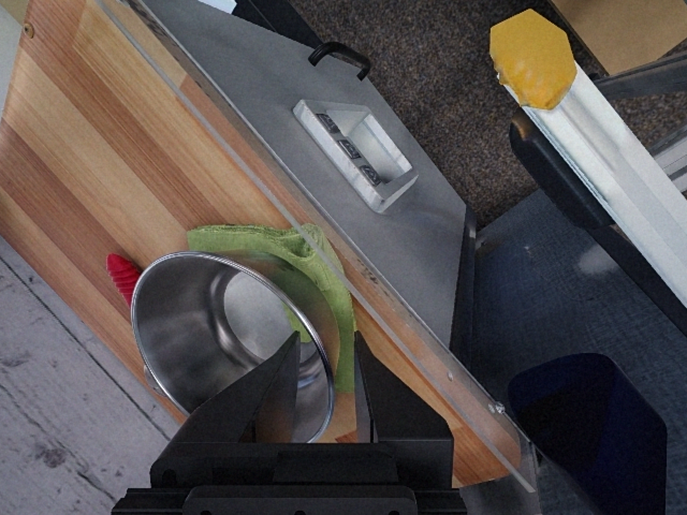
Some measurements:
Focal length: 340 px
What's the camera depth reading for the surface at (158,249)? Roughly is fine.
Answer: 23 cm.
What's the additional depth of the surface at (91,238) compared with the surface at (200,510)? Roughly is fine.
Answer: 18 cm.
Calculate the distance from the surface at (158,249) to the surface at (91,238). Roughly is fine.
Answer: 6 cm.
How far from the camera would you say the surface at (655,27) is? Roughly is fine.
Answer: 36 cm.
Does the surface at (131,57) appear deeper in the image than the surface at (111,202)? Answer yes or no.
Answer: No.
